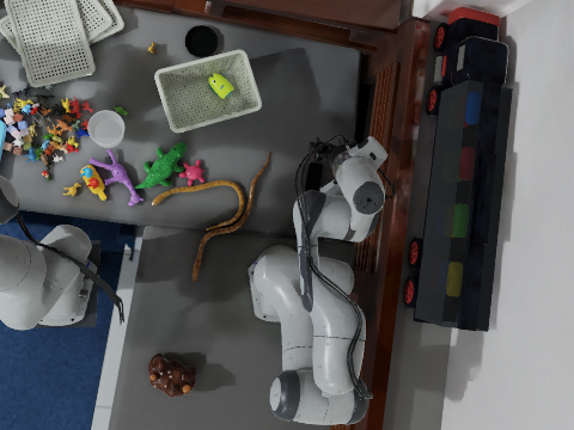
Operator: depth of the black toy car carrier
Robot: 5.5 feet
Operator: Teleop here, how wide is the plastic basket at pixel (x=239, y=59) so I can set the jaws?
Robot: 0.6 feet
Operator: Camera distance of the basket lid at pixel (x=92, y=66)?
Robot: 6.5 feet
